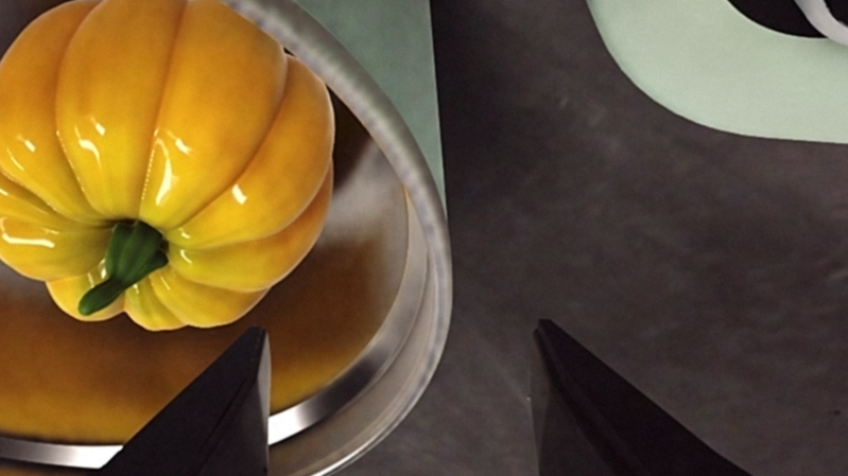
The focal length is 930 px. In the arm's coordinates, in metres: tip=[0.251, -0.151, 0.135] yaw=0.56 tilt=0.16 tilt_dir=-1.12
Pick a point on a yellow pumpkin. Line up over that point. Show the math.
Yellow pumpkin: at (98, 120)
Spot straight below the gripper: (400, 170)
Gap right in the image ≈ -0.058 m
Gap up in the image ≈ -0.006 m, after correcting for the viewing angle (in raw pixels, the point is above the landing spot)
Image right, in the arm's axes = (cos(yaw), sin(yaw)) = (cos(0.56), sin(0.56)) = (0.847, 0.531)
Image up, in the arm's axes = (-sin(yaw), cos(yaw)) = (-0.531, 0.847)
Move = gap right * image right + gap up * image up = -0.058 * (0.847, 0.531) + (-0.006) * (-0.531, 0.847) = (-0.046, -0.036) m
New position = tip + move = (0.251, -0.151) + (-0.046, -0.036) = (0.205, -0.187) m
Distance to move = sqrt((-0.046)^2 + (-0.036)^2) = 0.058 m
Already lined up (within 0.02 m)? 0.058 >= 0.02, so no
